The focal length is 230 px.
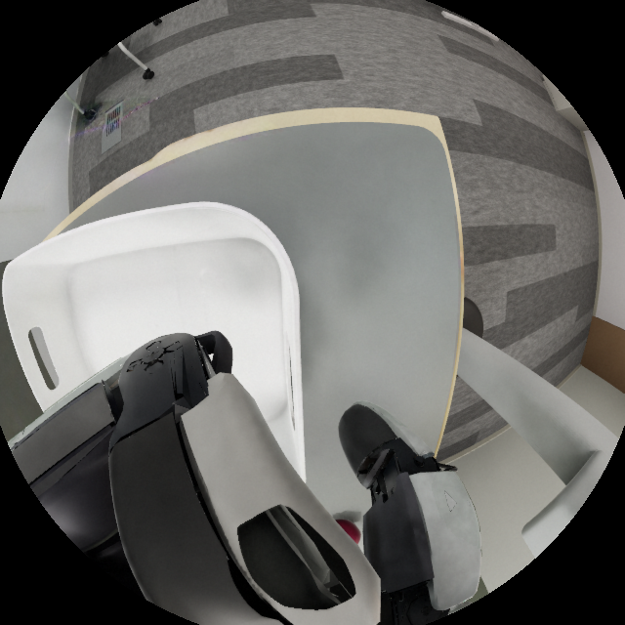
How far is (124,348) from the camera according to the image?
0.182 meters

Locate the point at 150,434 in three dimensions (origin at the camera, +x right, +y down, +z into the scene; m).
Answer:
(-0.016, 0.012, 0.017)

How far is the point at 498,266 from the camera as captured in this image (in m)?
1.023

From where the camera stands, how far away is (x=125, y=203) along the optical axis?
0.145 m

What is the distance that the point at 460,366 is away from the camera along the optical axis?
760 millimetres

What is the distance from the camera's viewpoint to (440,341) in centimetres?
21.1

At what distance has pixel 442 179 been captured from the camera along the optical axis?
163 millimetres

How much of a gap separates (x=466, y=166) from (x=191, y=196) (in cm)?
133.2

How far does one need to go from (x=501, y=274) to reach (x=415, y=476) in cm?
151.0

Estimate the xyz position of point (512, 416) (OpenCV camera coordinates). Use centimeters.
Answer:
(61.5, 32.0, 46.1)

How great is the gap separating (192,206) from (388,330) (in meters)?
0.182

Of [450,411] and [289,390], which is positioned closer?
[289,390]

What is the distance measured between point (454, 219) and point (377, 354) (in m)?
0.150

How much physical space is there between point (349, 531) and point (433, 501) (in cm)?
40.7

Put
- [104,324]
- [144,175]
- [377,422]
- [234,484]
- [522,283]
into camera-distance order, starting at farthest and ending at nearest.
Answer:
[522,283], [104,324], [144,175], [377,422], [234,484]

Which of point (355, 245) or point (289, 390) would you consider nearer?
point (289, 390)

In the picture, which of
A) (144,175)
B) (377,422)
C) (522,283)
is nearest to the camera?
(377,422)

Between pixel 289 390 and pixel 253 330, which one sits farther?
pixel 253 330

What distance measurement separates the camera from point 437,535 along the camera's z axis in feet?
0.109

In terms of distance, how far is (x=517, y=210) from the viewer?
92.5cm

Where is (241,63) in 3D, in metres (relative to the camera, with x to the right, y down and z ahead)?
(-0.350, -1.230, 0.605)

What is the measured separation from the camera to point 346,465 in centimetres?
25.7

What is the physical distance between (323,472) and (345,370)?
170 mm
